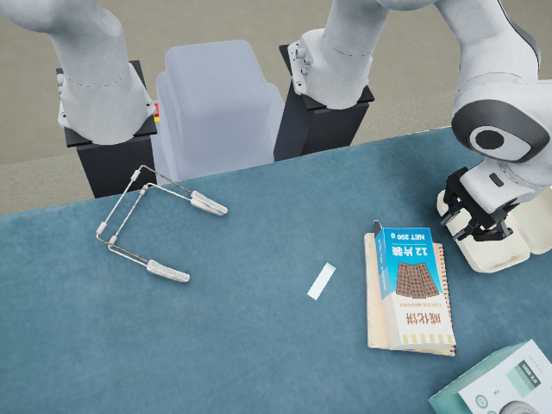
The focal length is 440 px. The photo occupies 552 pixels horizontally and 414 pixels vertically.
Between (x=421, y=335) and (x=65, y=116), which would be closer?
(x=421, y=335)

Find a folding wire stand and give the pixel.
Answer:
(159, 271)

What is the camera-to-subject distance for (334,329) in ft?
2.48

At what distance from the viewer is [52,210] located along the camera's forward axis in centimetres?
78.2

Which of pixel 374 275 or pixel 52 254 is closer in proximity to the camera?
pixel 52 254

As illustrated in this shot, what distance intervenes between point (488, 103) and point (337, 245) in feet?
1.29

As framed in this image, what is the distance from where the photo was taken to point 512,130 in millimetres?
521

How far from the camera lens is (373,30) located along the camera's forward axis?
2.771ft

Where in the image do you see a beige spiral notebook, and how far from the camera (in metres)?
(377, 325), 0.764 metres

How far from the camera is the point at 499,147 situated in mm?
546

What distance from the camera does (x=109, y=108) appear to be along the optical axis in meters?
0.80

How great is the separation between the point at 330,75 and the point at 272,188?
281 millimetres

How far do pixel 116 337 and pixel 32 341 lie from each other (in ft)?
0.40

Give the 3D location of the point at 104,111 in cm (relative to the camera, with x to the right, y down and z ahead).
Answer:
(-31.0, -17.3, 80.4)

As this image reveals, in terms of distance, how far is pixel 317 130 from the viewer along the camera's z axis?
1.06 metres

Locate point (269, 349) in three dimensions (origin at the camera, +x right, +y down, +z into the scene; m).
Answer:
(-0.011, 0.232, 0.723)

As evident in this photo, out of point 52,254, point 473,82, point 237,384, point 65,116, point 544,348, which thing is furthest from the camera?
point 65,116

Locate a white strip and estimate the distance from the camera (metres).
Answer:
[324, 277], 0.800 metres

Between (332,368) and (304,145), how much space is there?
1.829 feet

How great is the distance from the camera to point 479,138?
0.55m
